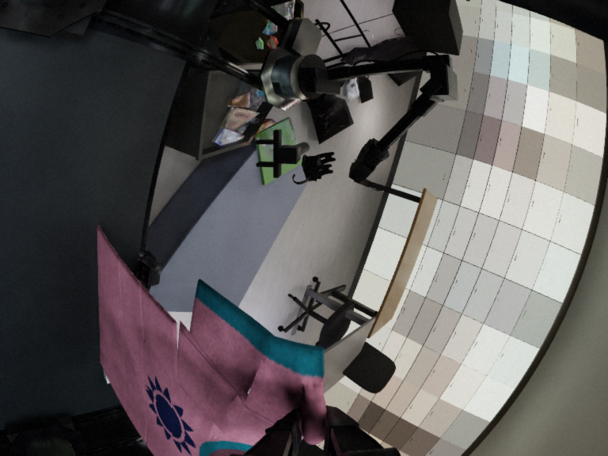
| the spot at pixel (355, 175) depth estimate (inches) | 22 |
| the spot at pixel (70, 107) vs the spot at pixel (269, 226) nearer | spot at pixel (70, 107) |
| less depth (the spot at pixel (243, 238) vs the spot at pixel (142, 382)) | spot at pixel (142, 382) |
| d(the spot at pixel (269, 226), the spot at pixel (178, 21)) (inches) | 45 |
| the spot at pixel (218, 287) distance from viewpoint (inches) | 52 |
